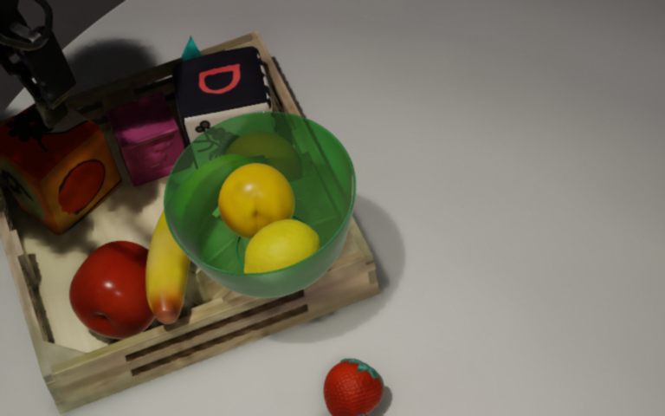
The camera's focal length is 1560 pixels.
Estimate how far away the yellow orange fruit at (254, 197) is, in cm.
125.2
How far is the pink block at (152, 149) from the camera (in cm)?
140.8
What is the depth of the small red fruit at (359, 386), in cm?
120.2
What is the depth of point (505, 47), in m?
1.483
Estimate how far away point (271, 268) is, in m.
1.220
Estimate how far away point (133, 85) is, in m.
1.444
